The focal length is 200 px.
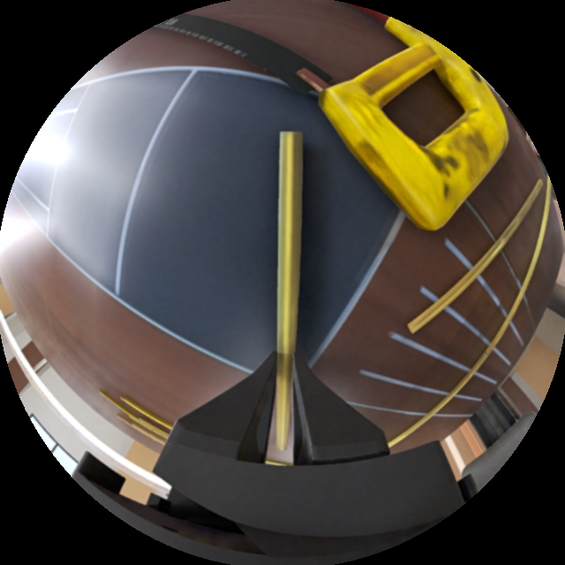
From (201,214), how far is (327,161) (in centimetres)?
6.9

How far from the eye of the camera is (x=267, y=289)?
0.104m

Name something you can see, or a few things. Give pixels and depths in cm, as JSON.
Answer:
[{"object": "yellow rod", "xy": [440, 303], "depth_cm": 9.8}, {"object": "long yellow strip", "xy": [468, 375], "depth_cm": 12.2}]

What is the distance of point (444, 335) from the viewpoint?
110mm

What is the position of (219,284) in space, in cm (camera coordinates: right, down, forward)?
(-3.5, 0.1, 10.5)

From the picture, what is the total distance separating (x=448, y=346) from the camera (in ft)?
0.373

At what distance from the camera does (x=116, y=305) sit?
0.378 feet

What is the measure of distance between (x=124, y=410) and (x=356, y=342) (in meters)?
0.300

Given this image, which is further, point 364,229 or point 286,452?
point 286,452

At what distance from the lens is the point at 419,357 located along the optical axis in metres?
0.117

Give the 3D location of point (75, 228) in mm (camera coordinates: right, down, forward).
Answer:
(-175, -46, 96)

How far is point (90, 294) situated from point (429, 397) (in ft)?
1.087

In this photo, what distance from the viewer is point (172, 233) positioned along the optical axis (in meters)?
0.097

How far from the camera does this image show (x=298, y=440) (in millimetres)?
71

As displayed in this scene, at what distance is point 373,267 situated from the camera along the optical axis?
98 millimetres

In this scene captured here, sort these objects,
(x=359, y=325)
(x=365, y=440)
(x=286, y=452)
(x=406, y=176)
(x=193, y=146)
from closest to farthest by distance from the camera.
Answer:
(x=365, y=440), (x=406, y=176), (x=193, y=146), (x=359, y=325), (x=286, y=452)

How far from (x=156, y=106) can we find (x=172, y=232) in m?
0.088

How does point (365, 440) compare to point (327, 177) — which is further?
point (327, 177)
